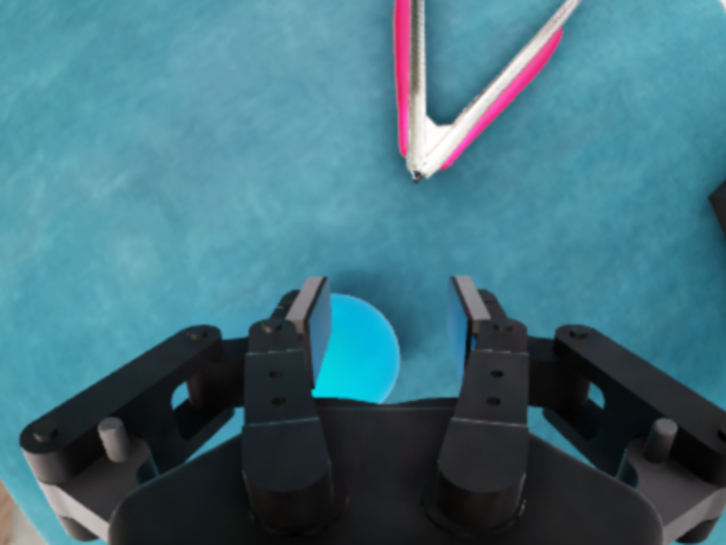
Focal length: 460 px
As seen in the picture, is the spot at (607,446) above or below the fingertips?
below
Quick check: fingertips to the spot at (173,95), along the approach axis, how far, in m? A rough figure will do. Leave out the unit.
0.11
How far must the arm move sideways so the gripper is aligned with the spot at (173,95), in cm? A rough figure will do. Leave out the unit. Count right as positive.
-13
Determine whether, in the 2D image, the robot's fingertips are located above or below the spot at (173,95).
below
